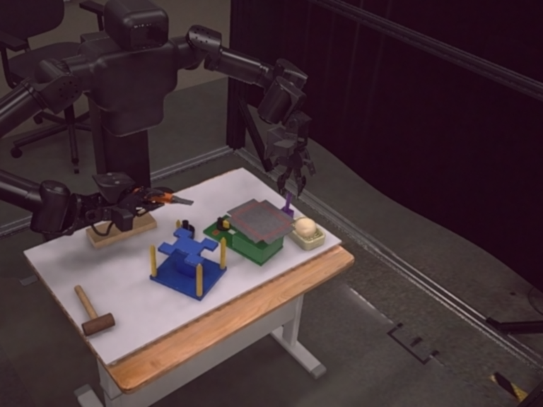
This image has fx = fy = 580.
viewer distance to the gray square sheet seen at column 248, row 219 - 171cm
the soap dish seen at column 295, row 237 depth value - 180cm
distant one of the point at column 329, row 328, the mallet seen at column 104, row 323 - the point at column 329, row 328
